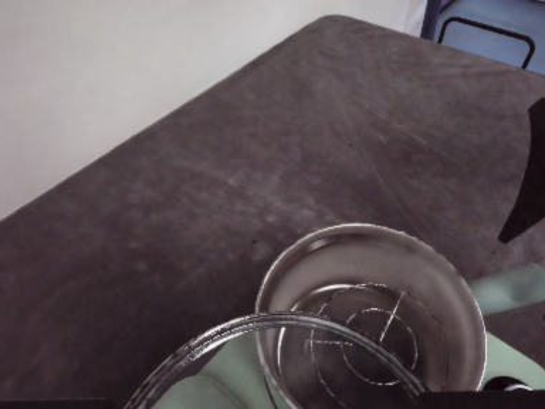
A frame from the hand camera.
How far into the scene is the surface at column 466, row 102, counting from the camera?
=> About 63.3 cm from the camera.
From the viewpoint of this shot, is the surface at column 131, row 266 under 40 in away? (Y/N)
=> Y.
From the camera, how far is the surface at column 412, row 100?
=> I'd say 64.4 cm.
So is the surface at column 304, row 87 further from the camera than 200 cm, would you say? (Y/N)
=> N.
